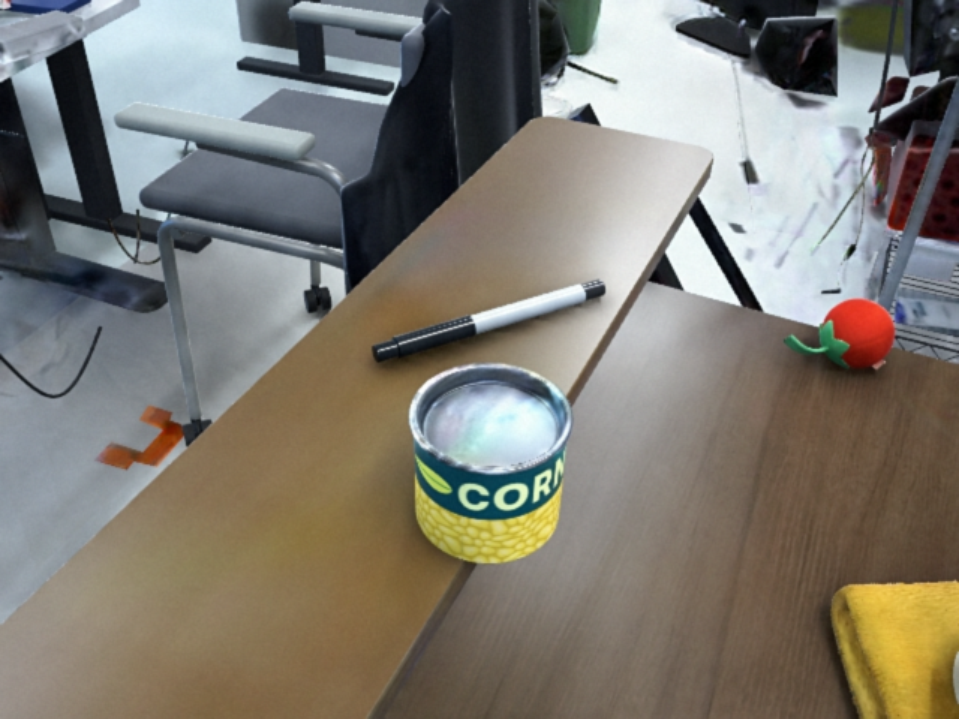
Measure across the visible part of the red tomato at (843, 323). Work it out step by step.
Actual size ≈ 4.9 cm
Endpoints: (832, 360), (852, 298)
Size in the image = sqrt((852 - 832)^2 + (360 - 298)^2) = 65 px
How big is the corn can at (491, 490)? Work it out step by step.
Actual size ≈ 8.4 cm
Endpoints: (491, 362), (491, 562)
Size in the image = 562 - 362 = 200 px
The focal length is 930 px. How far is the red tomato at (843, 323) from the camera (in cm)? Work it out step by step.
Depth = focal length * actual size / size in the image = 930 * 4.9 / 65 = 70.1 cm
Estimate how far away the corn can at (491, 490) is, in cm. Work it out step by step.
Depth = focal length * actual size / size in the image = 930 * 8.4 / 200 = 39.1 cm
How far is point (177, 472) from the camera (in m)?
0.42
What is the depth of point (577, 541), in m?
0.56
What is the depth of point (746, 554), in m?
0.56
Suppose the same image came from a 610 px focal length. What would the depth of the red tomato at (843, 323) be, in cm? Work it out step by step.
Depth = focal length * actual size / size in the image = 610 * 4.9 / 65 = 46.0 cm
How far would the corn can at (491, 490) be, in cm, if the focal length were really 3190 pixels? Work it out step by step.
Depth = focal length * actual size / size in the image = 3190 * 8.4 / 200 = 134.0 cm
